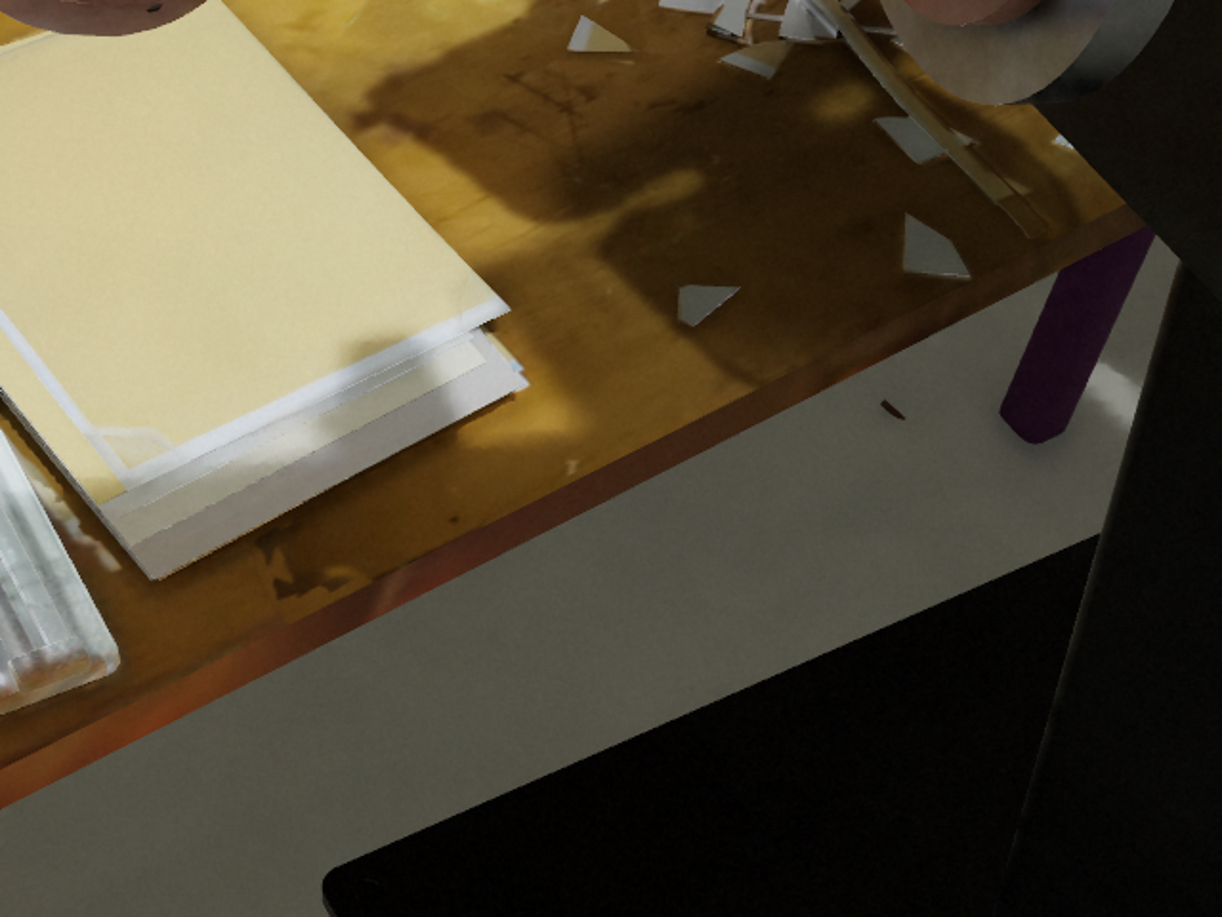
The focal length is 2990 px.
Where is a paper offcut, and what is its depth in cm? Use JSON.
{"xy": [925, 144], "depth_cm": 114.1}
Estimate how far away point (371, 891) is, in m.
1.404
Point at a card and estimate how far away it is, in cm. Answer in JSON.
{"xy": [159, 543], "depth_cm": 98.2}
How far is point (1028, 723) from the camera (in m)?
1.492
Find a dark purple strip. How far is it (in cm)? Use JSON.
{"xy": [1060, 339], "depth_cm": 196.8}
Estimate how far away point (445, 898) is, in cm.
140.3
